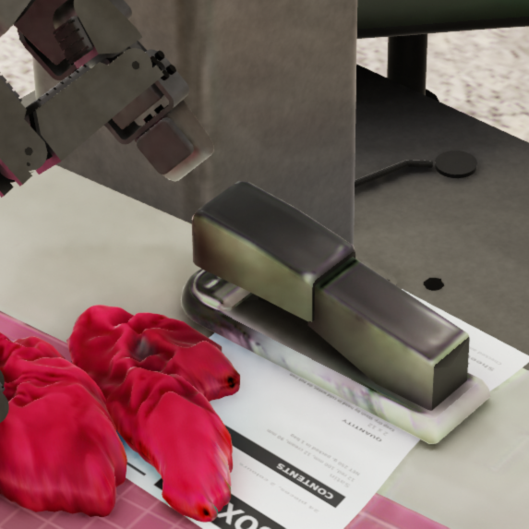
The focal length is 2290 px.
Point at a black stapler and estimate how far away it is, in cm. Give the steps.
Location: (285, 295)
Endpoints: (192, 235), (488, 397)
Span in pixels = sqrt((488 - 192)^2 + (397 - 235)^2) = 337 px
Actual span ≈ 12.9 cm
Depth = focal length * actual span / span in pixels = 2290 * 12.9 / 337 = 87.7 cm
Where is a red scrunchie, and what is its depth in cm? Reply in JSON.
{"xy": [162, 381], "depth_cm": 84.8}
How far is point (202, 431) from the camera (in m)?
0.83
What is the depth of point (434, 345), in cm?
83.9
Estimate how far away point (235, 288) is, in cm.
90.8
